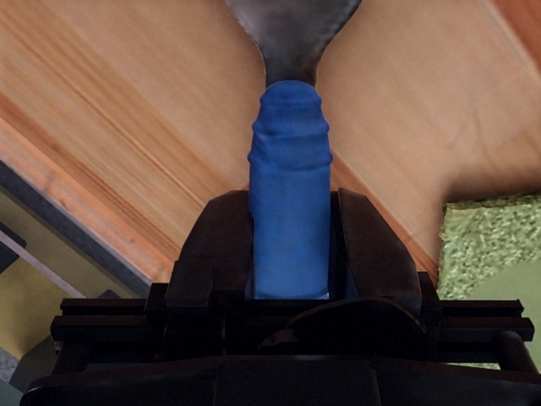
The surface at column 21, row 264 and the surface at column 444, row 24: distance in centimetres? Round it.
80 centimeters
The surface at column 75, row 310 and the surface at column 527, row 227: distance in centimetres? Round it.
14 centimeters
The surface at column 125, row 101 and the surface at column 444, row 381: distance in centimetres? Round it.
12 centimeters
How far back from the surface at column 444, row 24 is the surface at column 21, row 264 along the optical axis in centimetres? Round it.
68 centimeters
How far back from the lens is the surface at column 75, row 310 in centimetres? Round it.
13 centimeters
Who is nearer to the camera, the surface at column 527, row 227 or the surface at column 444, row 381?
the surface at column 444, row 381
Measure how much further back the surface at column 125, row 101 is relative to the surface at column 309, row 400. In centimetres, please. Round it.
8 centimeters
